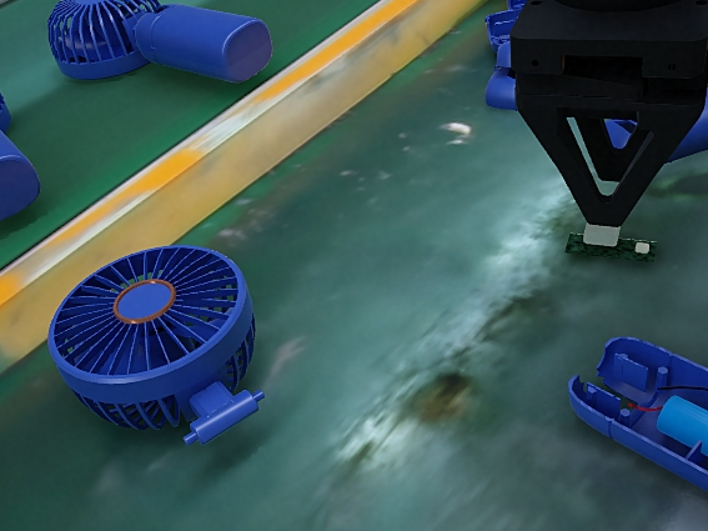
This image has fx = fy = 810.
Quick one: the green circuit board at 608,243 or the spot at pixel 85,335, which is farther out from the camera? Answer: the green circuit board at 608,243
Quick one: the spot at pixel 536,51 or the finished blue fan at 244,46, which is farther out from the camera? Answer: the finished blue fan at 244,46
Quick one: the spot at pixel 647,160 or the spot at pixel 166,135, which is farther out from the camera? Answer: the spot at pixel 166,135
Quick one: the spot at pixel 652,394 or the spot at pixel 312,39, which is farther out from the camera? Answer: the spot at pixel 312,39
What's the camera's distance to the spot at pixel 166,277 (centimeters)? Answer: 35.0 centimeters
